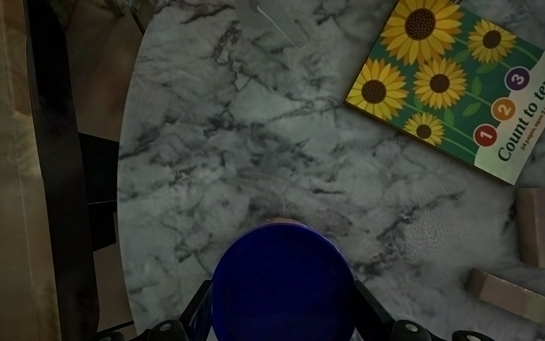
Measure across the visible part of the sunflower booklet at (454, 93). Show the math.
True size ≈ 13.3 cm
Endpoints: (428, 146), (490, 22)
Size in pixels = √((490 - 428)² + (146 - 22)²) = 139 px
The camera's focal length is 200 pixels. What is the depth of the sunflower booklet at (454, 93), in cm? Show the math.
Distance = focal length × true size / size in pixels = 200 × 13.3 / 139 = 19.1 cm
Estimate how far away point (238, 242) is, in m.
0.117
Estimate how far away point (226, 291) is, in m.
0.119
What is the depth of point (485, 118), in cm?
20.7
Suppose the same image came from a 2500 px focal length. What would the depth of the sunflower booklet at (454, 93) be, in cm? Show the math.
Distance = focal length × true size / size in pixels = 2500 × 13.3 / 139 = 239.2 cm
